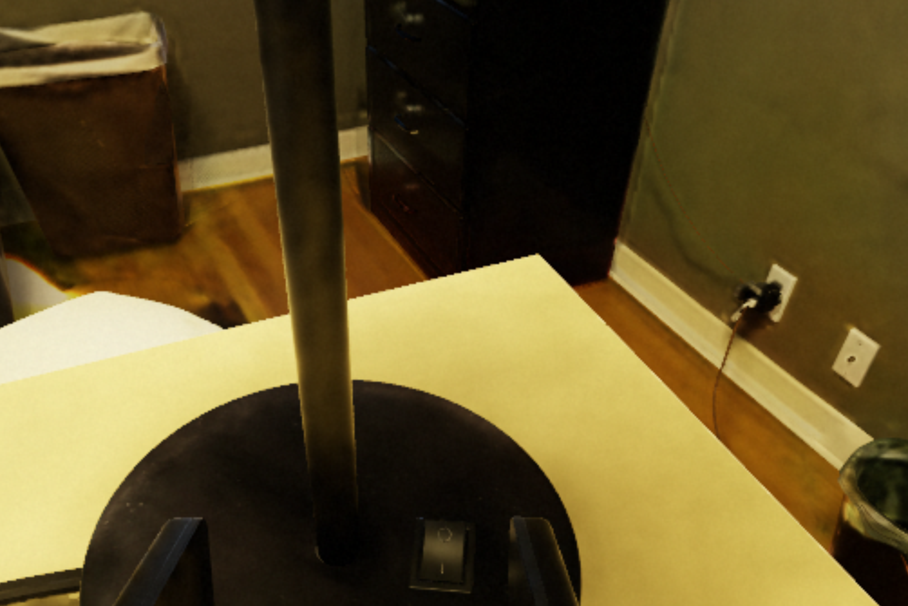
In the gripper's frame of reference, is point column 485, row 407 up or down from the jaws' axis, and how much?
Down: 0.5 inches
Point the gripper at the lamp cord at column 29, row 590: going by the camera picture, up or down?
Down
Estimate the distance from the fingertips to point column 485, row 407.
5.3 inches
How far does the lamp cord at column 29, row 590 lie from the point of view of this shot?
7.9 inches
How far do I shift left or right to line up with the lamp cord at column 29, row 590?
Left: 3.5 inches
